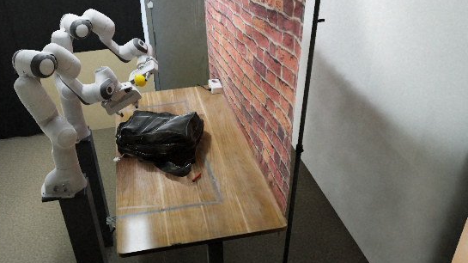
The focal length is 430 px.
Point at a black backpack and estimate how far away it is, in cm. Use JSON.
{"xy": [175, 142], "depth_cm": 220.5}
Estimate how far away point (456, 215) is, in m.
1.89
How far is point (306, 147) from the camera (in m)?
3.57
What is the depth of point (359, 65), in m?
2.54
